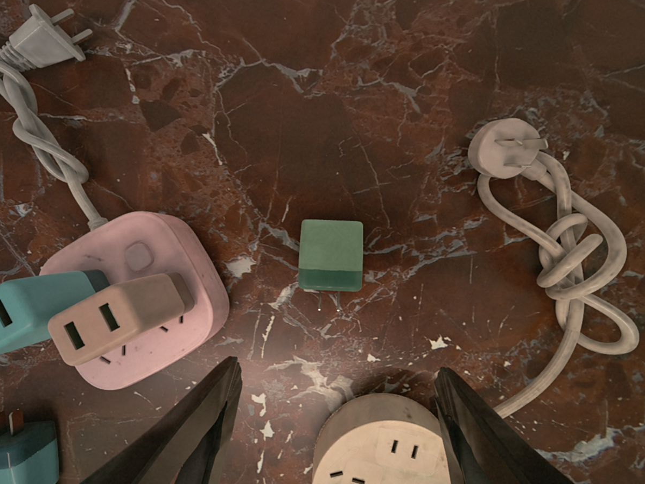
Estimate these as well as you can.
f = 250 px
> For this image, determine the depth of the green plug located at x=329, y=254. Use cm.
Approximately 15.5cm.
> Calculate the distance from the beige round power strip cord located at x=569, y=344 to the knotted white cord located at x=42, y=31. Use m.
Close to 0.402m.
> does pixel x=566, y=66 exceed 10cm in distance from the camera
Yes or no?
Yes
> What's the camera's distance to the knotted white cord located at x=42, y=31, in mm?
Roughly 164mm.
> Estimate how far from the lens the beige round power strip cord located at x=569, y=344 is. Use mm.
Estimated at 159mm.
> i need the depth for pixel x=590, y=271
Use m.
Looks like 0.176m.
